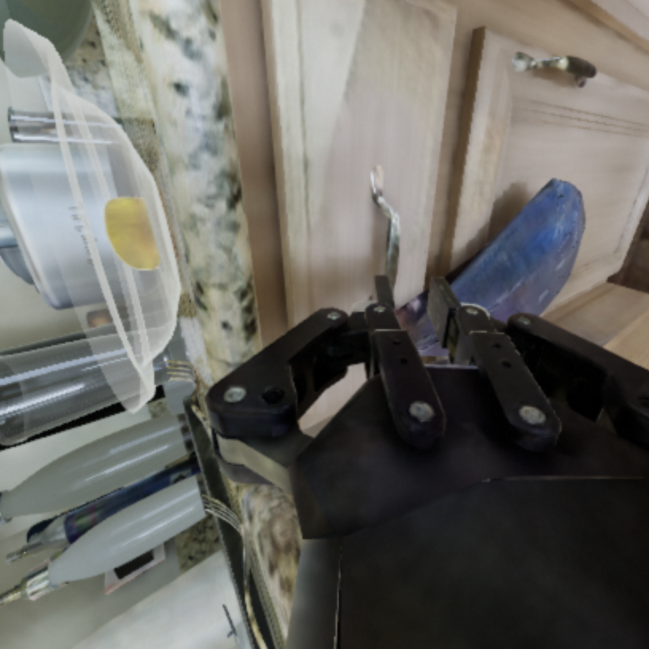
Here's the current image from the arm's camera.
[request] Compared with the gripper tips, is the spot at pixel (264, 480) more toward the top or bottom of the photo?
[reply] bottom
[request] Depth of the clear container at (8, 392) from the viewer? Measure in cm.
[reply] 31.3 cm
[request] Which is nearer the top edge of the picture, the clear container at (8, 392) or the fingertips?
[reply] the fingertips
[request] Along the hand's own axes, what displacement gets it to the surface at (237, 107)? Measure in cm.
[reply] left: 9.2 cm / up: 9.3 cm / forward: 3.9 cm
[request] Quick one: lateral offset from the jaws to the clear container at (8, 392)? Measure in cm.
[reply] left: 38.3 cm
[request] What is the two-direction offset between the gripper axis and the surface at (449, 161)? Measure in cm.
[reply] right: 5.4 cm / up: 6.2 cm
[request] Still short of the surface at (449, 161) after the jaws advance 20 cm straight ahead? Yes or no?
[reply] no
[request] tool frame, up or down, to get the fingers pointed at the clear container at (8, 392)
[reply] down
